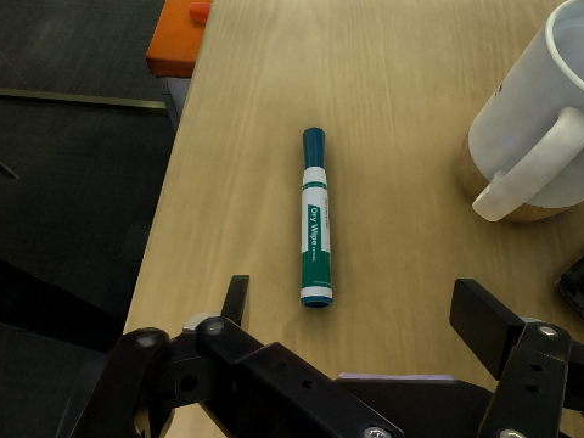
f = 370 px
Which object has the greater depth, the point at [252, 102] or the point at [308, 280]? The point at [252, 102]
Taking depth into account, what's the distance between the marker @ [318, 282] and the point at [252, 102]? About 16.6 centimeters
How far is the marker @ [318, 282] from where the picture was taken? About 22.3 centimeters
